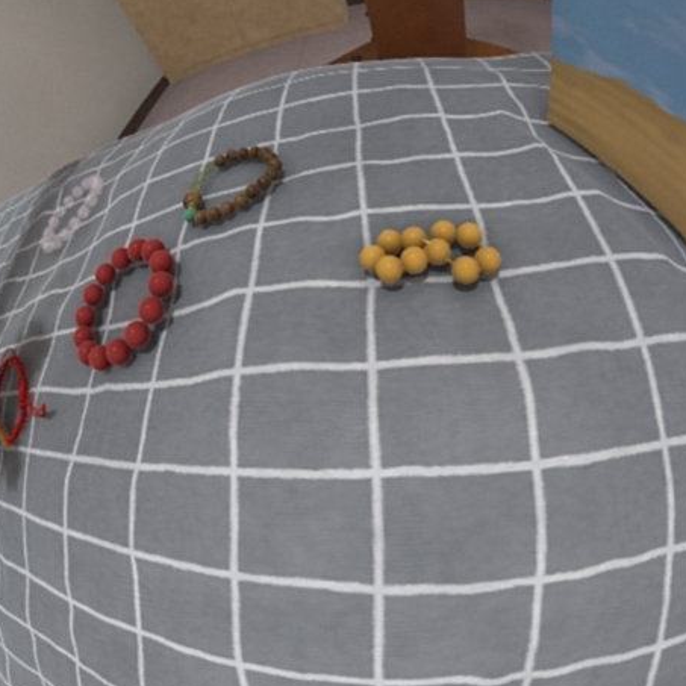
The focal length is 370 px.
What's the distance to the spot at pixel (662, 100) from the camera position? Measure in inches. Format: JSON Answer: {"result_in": 3}
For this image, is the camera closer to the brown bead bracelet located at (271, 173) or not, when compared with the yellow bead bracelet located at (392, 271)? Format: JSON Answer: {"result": false}
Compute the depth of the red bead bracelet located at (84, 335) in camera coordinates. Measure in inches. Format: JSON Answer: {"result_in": 7}
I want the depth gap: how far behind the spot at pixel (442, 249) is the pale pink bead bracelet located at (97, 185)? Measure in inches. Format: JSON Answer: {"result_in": 4}
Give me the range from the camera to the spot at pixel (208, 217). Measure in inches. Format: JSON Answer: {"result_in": 7}
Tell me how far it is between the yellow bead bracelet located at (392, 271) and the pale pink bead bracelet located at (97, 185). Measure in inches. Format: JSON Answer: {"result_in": 11}
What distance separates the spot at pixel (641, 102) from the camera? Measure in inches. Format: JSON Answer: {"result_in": 4}
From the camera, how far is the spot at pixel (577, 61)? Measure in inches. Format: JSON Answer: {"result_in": 5}
